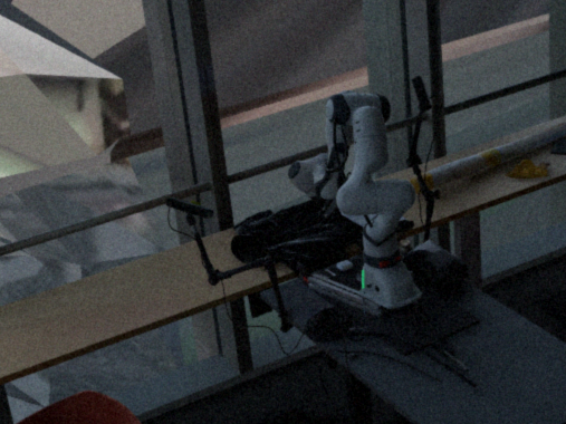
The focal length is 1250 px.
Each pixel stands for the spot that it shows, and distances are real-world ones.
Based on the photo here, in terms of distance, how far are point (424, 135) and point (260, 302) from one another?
1.009m

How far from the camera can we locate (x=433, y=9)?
501.8 centimetres

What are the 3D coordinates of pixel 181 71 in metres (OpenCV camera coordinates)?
(-0.384, -0.530, 4.747)

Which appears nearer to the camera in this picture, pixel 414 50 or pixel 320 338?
pixel 320 338

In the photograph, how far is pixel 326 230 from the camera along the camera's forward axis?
472.2 centimetres

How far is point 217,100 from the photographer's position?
4687 mm

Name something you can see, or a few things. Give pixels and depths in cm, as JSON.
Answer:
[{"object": "yellow wrapper", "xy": [525, 169], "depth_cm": 499.2}]

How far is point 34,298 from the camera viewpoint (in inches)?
178.05

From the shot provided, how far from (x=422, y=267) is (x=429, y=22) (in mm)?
1215

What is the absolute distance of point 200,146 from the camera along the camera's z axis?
481.0 cm

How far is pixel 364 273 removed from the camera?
13.667 ft

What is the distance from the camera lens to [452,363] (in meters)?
3.881

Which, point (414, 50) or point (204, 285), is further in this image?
point (414, 50)

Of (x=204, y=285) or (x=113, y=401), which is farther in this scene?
(x=204, y=285)

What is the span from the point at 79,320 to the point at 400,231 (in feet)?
4.026

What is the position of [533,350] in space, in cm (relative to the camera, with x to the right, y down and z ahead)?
(78.0, 43.3, 389.5)

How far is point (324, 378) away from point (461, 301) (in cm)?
114.2

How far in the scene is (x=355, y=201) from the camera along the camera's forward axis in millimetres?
4025
